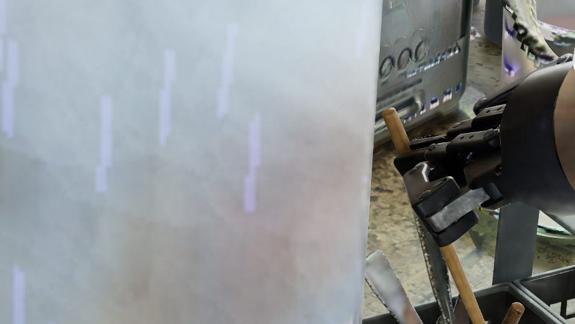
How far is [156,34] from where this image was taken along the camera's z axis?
2.962 ft

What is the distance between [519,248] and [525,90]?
1.467ft

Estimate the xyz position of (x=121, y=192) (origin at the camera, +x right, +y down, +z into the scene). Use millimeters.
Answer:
(-61, 11, 916)

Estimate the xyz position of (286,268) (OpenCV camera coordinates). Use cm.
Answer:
(0.0, 4.3, 102.8)

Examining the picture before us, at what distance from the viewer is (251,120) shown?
97.2cm

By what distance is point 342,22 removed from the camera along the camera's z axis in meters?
1.004

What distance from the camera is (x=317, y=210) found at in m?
1.034

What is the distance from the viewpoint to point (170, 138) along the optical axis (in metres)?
0.931

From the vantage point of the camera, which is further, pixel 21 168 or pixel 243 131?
pixel 243 131

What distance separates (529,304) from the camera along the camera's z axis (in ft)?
5.333

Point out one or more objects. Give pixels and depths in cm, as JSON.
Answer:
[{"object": "silver utensil", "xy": [375, 268], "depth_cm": 159.3}, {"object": "wooden utensil", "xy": [517, 314], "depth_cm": 150.4}, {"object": "wooden stick", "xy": [480, 322], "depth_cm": 138.8}]

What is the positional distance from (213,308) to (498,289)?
0.674m

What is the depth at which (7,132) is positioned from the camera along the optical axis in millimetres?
851

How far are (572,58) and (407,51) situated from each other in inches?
31.45

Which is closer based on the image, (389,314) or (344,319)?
(344,319)

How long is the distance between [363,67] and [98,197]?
167 mm

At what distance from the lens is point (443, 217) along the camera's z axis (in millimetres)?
1232
